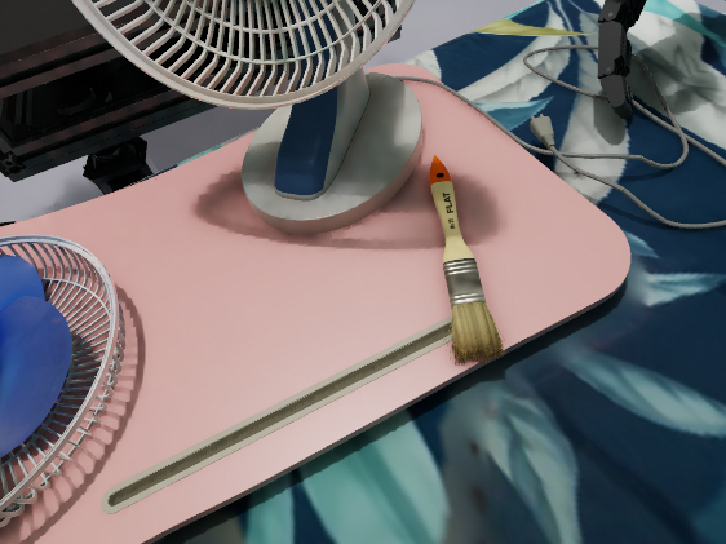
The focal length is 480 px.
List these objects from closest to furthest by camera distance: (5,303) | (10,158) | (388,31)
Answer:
(388,31)
(5,303)
(10,158)

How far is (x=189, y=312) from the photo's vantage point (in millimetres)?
405

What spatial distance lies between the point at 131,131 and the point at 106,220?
0.163 metres

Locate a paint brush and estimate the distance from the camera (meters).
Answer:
[469, 341], 0.335 meters

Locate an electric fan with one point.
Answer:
(319, 141)

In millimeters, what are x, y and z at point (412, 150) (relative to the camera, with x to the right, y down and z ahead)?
(47, -116, 461)

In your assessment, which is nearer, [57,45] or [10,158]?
[57,45]

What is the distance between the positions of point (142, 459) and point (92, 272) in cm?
18.5

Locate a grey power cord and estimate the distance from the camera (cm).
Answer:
(539, 129), 47.0 cm

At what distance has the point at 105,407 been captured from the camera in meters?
0.347

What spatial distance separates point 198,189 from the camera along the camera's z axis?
0.502 m

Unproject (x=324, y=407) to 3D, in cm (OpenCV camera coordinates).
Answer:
(-2.7, 9.7, 33.6)

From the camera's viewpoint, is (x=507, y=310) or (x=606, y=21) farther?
(x=606, y=21)

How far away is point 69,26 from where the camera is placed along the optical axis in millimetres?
507

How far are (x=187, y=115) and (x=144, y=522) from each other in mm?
484

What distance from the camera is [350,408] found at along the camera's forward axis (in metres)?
0.333

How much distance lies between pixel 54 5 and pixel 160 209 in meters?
0.286

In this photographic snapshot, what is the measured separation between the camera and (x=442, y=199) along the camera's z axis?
42.7 centimetres

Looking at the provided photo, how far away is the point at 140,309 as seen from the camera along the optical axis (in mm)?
415

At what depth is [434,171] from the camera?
17.77 inches
